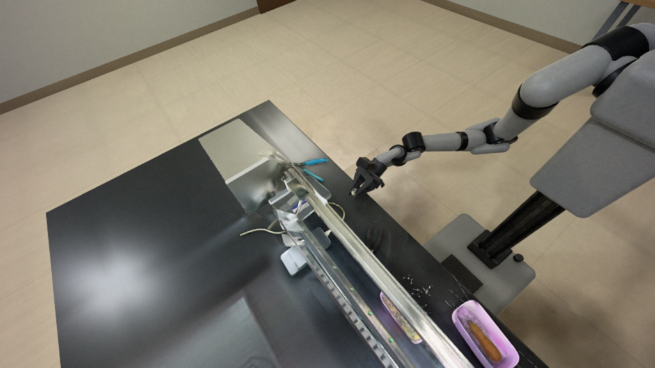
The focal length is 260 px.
Query: Taking the metal rail at pixel (340, 282) as the reference, how far behind it is point (157, 209) in depth?
Result: 31.7 centimeters.
Query: Estimate the real-world distance between the metal rail at pixel (340, 282) and point (214, 326).
Result: 37.7 centimeters.
Query: Give me the range from the camera to point (286, 163).
Result: 81.9 centimeters.
Query: Judging from the image, how far is point (300, 157) from point (286, 163)?
Result: 19.0 centimeters.
